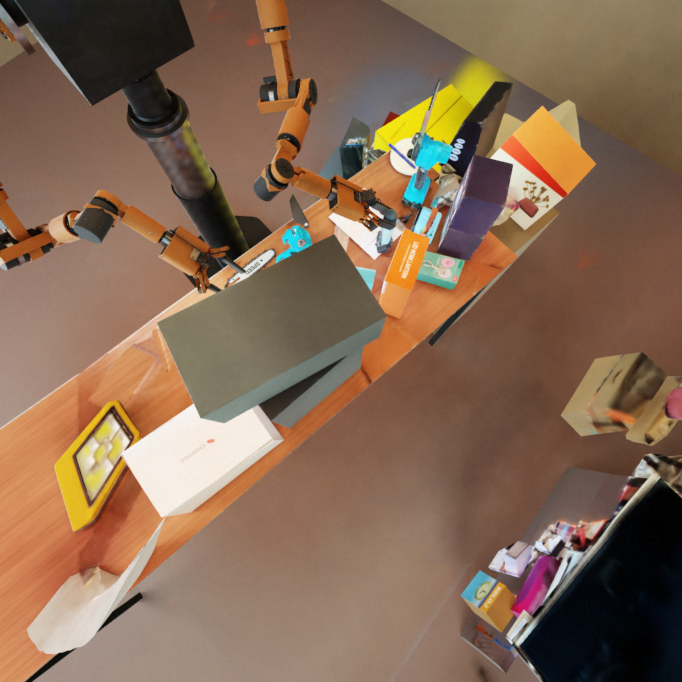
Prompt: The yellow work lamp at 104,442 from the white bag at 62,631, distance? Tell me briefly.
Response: Around 40.9 cm, point to point.

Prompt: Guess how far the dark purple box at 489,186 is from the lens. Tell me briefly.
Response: 94.7 cm from the camera.

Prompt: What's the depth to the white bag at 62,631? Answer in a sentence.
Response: I'd estimate 81.7 cm.

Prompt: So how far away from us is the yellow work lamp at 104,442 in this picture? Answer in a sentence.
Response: It's 99.6 cm away.

